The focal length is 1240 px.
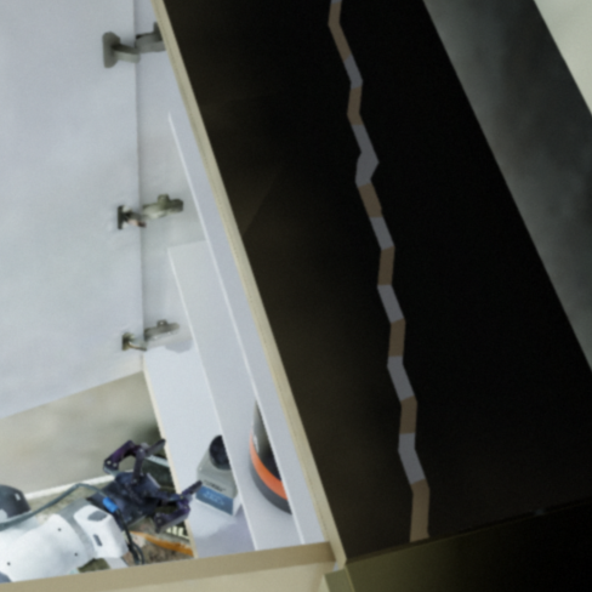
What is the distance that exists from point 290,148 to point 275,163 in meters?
0.024

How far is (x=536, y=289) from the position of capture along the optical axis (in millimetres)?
1173

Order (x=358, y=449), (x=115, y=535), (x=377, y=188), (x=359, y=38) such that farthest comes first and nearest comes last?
(x=115, y=535), (x=359, y=38), (x=377, y=188), (x=358, y=449)

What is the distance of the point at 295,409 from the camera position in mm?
1088

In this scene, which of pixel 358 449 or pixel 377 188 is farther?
pixel 377 188

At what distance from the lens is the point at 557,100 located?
111.3 cm

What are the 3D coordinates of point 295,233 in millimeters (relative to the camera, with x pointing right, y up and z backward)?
(0, 59, -1181)

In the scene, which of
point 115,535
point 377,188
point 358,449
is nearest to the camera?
point 358,449

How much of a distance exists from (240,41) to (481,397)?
46.4 centimetres

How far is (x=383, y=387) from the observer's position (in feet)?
3.608

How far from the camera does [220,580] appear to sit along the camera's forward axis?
3.415ft

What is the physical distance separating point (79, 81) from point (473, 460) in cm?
80.4

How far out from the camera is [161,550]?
273.2 centimetres

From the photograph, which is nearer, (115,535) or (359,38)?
(359,38)

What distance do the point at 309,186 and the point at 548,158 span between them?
23.0 cm

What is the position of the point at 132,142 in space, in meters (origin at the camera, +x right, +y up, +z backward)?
(-0.227, 0.213, -1.751)

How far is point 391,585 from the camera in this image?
1.013 meters

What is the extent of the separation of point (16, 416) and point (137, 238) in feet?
1.975

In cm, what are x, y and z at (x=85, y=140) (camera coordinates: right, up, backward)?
(-28.4, 21.0, -170.5)

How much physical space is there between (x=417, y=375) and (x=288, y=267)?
0.160 metres

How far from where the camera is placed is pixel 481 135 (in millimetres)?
1269

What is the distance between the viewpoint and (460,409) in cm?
109.5
